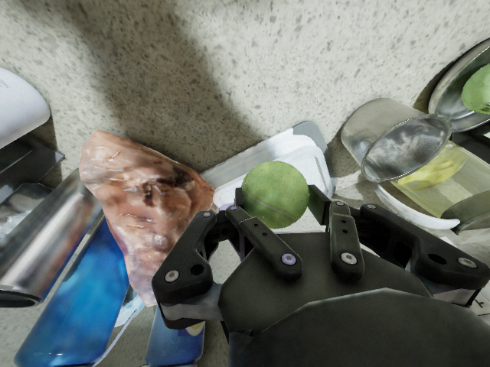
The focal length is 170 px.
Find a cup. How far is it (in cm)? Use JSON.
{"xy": [392, 155], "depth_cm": 27.7}
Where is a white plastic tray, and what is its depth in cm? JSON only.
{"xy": [243, 160], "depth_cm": 30.5}
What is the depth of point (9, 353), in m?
0.352
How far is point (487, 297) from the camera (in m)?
0.203
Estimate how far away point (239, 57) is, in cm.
20.8
